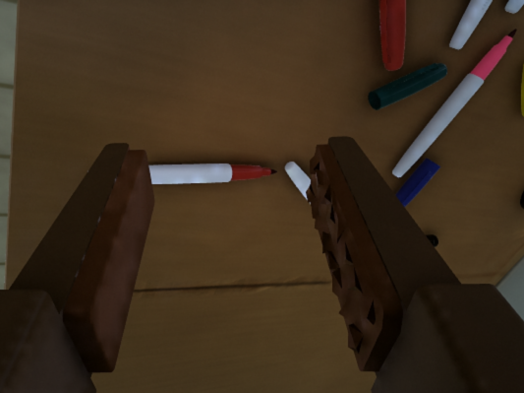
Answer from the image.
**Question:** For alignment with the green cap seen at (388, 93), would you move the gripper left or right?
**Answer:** Right

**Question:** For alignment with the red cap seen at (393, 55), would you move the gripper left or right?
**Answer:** Right

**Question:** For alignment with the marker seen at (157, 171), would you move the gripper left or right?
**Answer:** Left

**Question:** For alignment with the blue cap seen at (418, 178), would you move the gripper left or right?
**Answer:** Right

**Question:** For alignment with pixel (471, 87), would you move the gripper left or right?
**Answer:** Right

